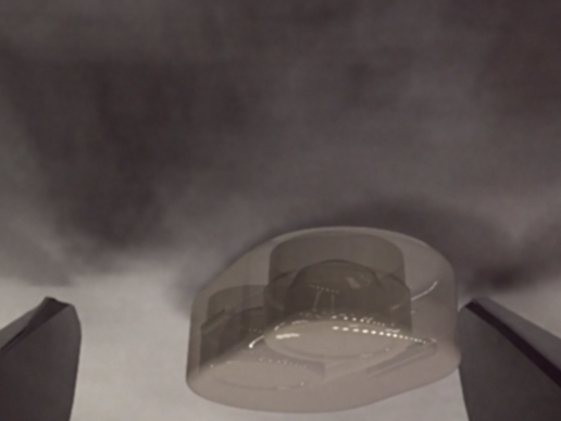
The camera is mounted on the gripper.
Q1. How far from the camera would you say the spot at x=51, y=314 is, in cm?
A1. 13.1 centimetres.

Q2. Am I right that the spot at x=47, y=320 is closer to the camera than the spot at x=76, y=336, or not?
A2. Yep.

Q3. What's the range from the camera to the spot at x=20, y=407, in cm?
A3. 11.2 centimetres.

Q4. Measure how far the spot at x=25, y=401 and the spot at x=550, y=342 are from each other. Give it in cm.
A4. 7.9 centimetres.

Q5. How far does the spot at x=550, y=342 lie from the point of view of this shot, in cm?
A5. 11.5 centimetres.

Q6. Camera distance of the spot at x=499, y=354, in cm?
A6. 12.1 centimetres.

